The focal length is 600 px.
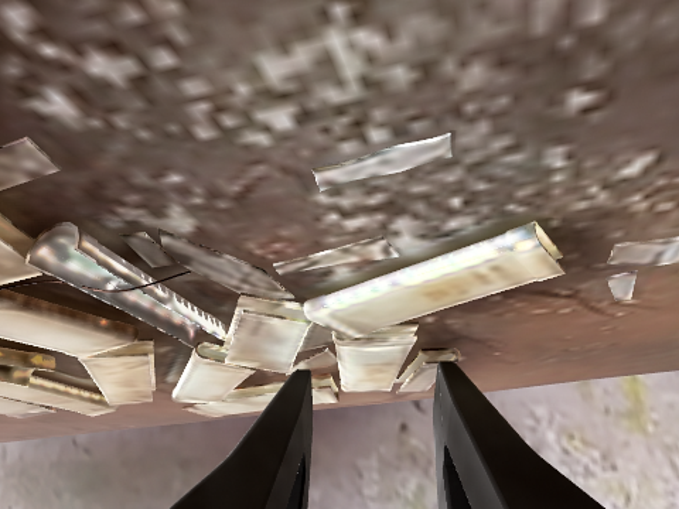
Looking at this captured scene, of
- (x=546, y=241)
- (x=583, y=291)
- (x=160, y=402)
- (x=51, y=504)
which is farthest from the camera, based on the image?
(x=51, y=504)

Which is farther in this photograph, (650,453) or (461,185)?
(650,453)

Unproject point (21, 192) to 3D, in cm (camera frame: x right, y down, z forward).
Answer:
(-3.6, -0.7, 6.9)

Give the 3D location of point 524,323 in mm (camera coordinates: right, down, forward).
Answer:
(36, 13, 115)

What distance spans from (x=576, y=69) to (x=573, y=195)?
0.075 ft

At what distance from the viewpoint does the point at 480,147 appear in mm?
63

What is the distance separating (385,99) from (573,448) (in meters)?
0.201

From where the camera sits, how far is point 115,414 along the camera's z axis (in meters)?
0.179

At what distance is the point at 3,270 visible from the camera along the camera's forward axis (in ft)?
0.253

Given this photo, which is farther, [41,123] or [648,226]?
[648,226]

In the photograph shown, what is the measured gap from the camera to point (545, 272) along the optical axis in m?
0.083

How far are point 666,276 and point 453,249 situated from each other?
0.128 ft

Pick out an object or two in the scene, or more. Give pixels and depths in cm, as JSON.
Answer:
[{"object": "slot insulator", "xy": [427, 294], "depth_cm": 8.9}]

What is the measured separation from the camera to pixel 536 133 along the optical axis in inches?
2.41

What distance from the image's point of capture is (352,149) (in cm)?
6.3

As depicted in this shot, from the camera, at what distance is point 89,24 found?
0.047m

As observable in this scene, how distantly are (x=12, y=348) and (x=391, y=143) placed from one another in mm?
95

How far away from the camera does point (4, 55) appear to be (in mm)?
50
